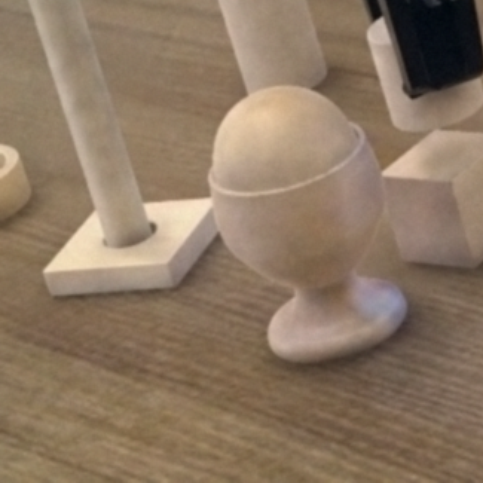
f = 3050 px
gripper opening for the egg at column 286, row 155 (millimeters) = 40
